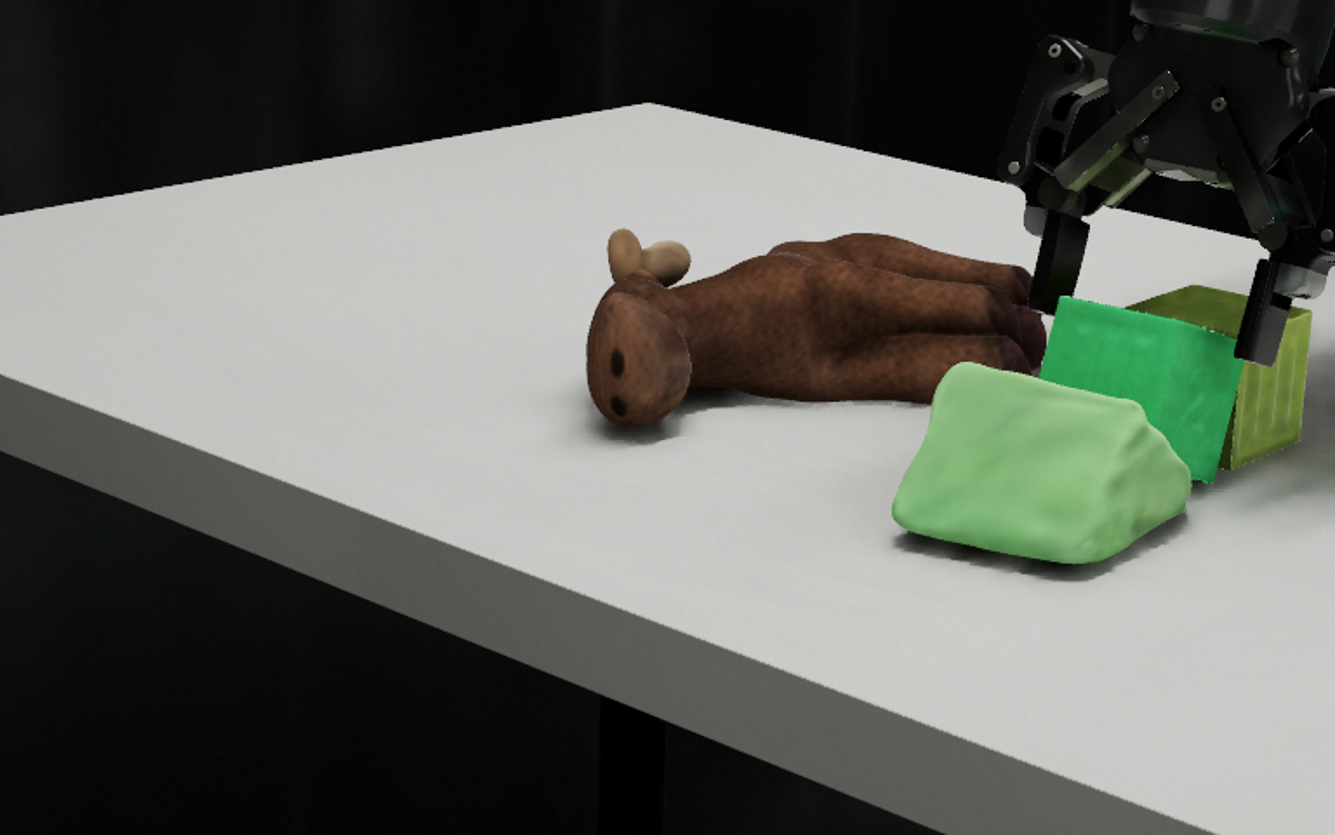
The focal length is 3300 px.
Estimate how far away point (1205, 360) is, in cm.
121.9
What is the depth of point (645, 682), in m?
1.09
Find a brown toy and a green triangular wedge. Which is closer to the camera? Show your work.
Brown toy: at (774, 324), depth: about 131.9 cm
Green triangular wedge: at (981, 444), depth: about 116.0 cm
Comparison: 116.0 < 131.9
Closer: green triangular wedge
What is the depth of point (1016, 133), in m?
1.26
